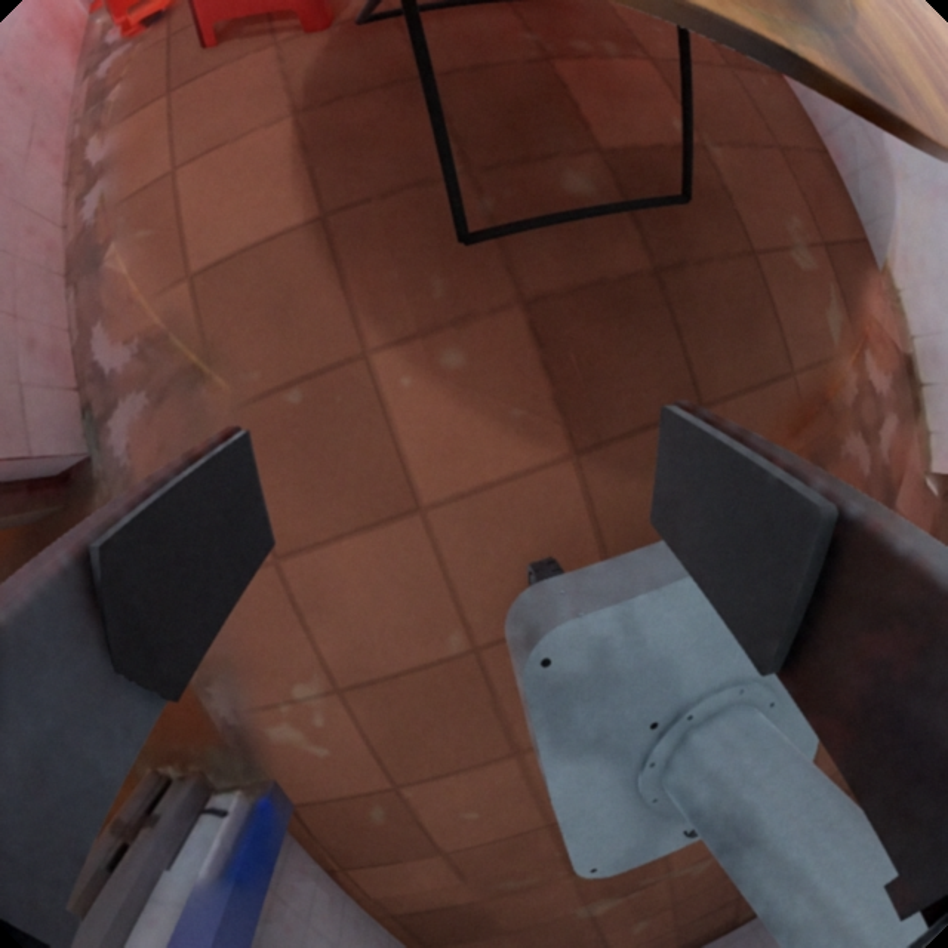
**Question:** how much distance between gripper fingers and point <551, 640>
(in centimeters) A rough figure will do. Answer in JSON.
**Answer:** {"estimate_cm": 43}

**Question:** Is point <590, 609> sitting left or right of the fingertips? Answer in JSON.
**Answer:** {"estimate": "right"}

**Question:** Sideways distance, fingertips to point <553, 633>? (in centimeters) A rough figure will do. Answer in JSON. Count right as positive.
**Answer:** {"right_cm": 10}

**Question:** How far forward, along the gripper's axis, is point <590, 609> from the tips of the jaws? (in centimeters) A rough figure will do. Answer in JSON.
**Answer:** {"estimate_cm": 30}

